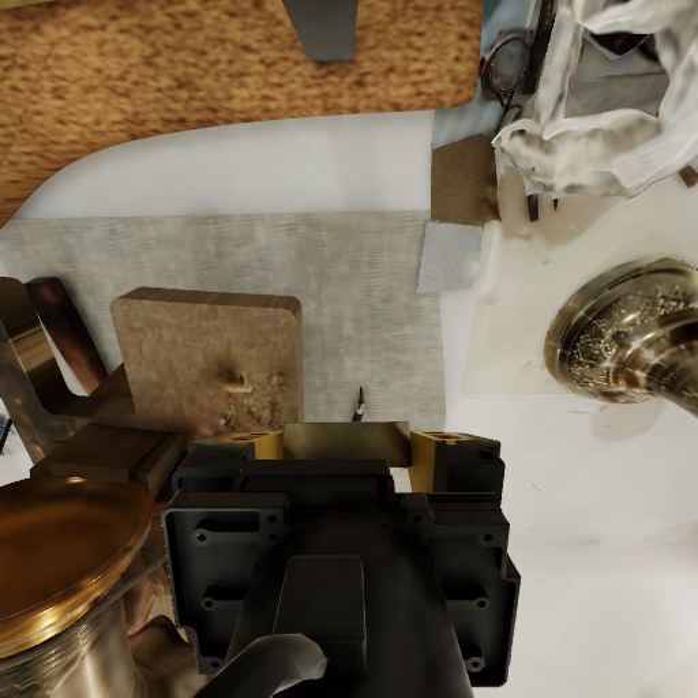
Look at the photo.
Operator: pointing at the eyeglasses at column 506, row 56: required horizontal and vertical move
a) 167 mm to the right / 322 mm down
b) 167 mm to the left / 322 mm up
c) 167 mm to the left / 322 mm down
d) 167 mm to the right / 322 mm up
Robot: d)
Operator: Along the gripper's axis, how far is the eyeglasses ahead of the jaws?
a) 366 mm
b) 232 mm
c) 94 mm
d) 148 mm
Robot: b)
Operator: Is the flat grey square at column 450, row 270 within a radius of 500 mm around the gripper fingertips?
a) No
b) Yes
Robot: b)
